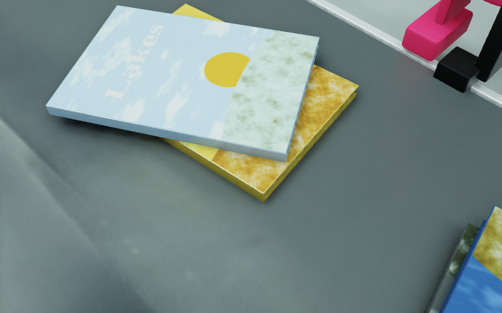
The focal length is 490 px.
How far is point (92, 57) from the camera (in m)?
0.470
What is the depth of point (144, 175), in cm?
41.6
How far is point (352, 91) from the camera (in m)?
0.454
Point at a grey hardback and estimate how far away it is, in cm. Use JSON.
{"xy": [437, 302], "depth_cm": 32.1}
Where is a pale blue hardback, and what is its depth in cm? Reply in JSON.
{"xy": [259, 93], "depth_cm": 43.7}
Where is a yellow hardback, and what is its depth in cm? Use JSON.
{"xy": [252, 172], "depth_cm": 40.0}
